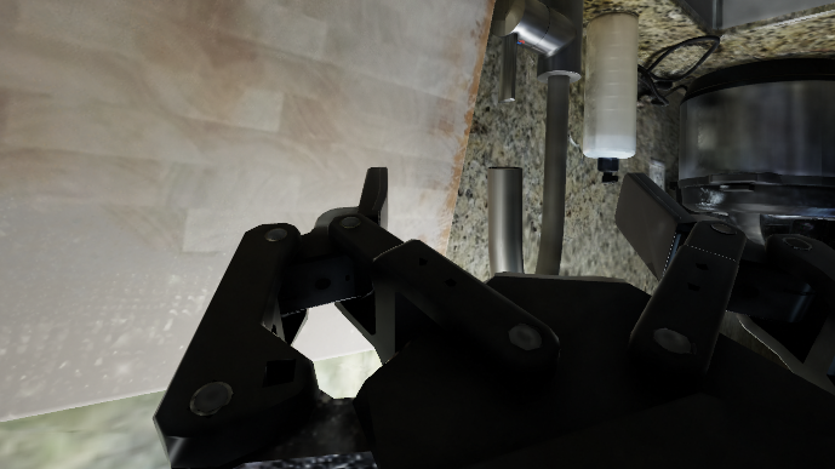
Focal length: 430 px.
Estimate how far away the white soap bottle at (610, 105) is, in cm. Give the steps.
True size ≈ 17.8 cm
Edge pixels: (609, 157), (612, 12)
Size in pixels = √((612 - 609)² + (157 - 12)²) = 145 px
Distance from the camera = focal length · true size / size in pixels = 430 · 17.8 / 145 = 52.8 cm
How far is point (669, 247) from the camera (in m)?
0.126
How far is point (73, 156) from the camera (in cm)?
21.0
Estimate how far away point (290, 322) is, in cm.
11.1
